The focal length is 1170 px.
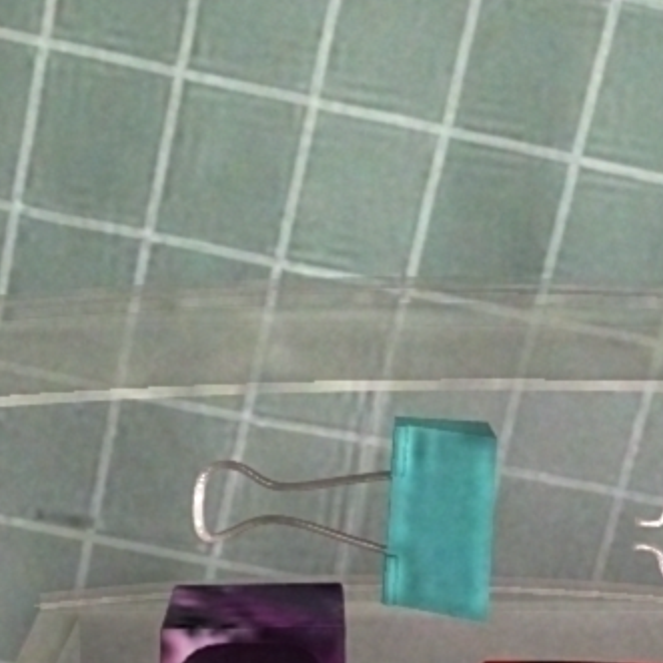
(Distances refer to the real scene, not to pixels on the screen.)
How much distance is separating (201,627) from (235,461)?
0.096 feet

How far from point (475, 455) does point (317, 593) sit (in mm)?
39

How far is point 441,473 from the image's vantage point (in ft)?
0.681

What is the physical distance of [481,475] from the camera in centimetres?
20.6

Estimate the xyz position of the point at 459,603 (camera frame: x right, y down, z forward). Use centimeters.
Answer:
(2.3, 4.9, 21.1)

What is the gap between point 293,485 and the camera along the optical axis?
0.691ft

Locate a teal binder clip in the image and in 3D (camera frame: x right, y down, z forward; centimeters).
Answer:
[427, 497], at (1.7, 3.0, 20.9)

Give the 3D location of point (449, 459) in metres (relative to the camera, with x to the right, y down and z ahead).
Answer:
(0.021, 0.023, 0.207)

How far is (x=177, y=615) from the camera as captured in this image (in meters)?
0.205

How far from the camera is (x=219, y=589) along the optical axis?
8.48 inches

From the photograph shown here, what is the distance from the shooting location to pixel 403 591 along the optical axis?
0.214 metres

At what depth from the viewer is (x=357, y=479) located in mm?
211

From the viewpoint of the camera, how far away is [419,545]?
21.1 centimetres
